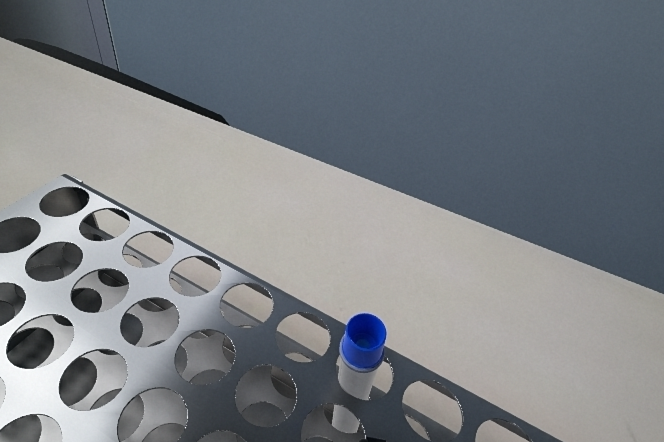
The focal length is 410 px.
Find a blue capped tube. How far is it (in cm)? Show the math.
Location: (356, 383)
Edge pixels: (340, 362), (375, 373)
Span in the image = √((375 − 340)² + (373 − 362)²) = 37 px
Real span ≈ 1.2 cm
Depth = focal length × real span ÷ span in the image = 410 × 1.2 ÷ 37 = 13.3 cm
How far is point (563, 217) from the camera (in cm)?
61.1
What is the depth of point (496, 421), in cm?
15.3
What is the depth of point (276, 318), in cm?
16.2
